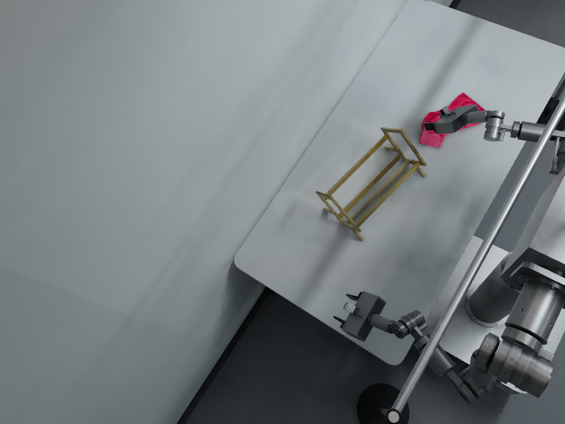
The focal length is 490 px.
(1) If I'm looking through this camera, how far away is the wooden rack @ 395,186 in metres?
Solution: 2.02 m
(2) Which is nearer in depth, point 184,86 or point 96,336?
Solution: point 184,86
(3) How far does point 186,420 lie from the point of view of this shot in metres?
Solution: 2.62 m
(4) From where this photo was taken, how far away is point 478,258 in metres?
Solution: 1.19 m
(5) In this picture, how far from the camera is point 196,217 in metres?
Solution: 1.69 m
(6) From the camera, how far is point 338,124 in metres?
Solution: 2.27 m
